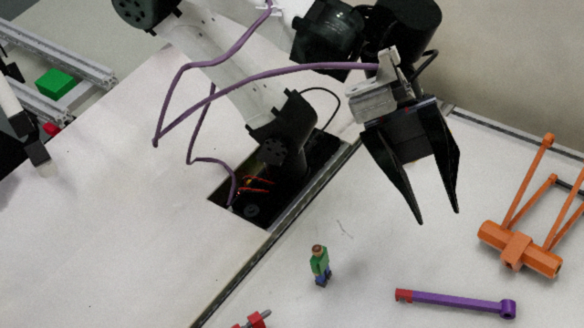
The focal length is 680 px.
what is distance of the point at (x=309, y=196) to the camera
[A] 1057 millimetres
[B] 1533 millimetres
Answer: [A]
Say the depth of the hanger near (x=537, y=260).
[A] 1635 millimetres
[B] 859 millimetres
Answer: [B]
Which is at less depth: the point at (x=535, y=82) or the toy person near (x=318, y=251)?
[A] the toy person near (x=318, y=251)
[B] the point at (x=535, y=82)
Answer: [A]
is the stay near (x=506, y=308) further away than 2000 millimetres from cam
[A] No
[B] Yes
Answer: [A]
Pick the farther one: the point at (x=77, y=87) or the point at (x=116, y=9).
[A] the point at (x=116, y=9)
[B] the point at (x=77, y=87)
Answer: [B]
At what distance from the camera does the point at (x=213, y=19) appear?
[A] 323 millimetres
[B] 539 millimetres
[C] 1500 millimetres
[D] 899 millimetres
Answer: [D]
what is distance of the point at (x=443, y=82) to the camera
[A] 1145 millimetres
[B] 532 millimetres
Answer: [A]
